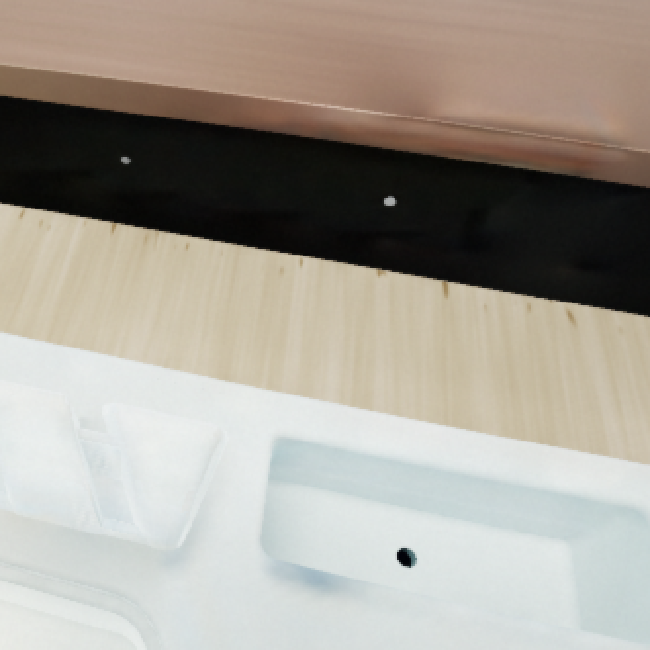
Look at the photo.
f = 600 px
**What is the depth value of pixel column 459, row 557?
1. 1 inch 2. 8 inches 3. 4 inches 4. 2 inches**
2. 8 inches

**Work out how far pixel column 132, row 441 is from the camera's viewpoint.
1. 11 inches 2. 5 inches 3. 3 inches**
2. 5 inches

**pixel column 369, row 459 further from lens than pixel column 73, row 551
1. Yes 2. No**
1. Yes

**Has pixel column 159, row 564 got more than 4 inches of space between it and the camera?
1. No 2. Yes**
2. Yes

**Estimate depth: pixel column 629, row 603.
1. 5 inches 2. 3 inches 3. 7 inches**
3. 7 inches

